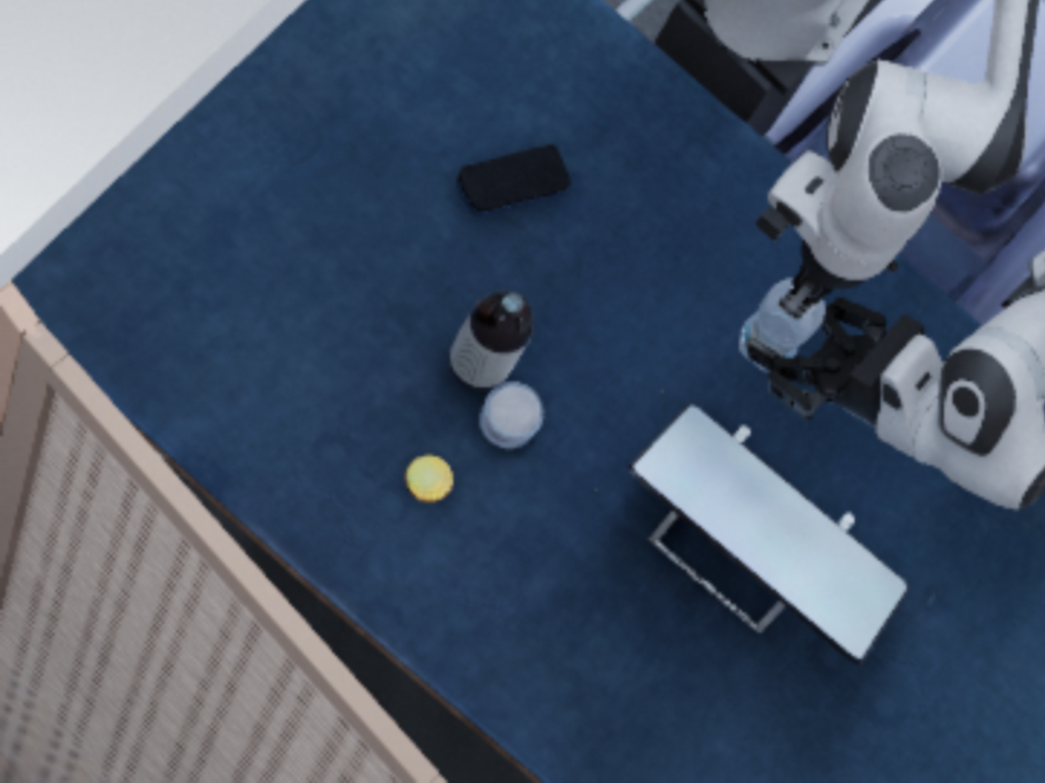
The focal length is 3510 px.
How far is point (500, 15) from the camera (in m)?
3.80
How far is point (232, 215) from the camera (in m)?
3.64
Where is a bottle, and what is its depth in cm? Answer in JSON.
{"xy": [486, 362], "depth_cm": 355.2}
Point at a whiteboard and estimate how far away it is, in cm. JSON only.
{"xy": [841, 596], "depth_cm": 352.7}
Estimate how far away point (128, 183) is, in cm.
362.3
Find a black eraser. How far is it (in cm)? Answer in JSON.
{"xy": [541, 163], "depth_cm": 372.3}
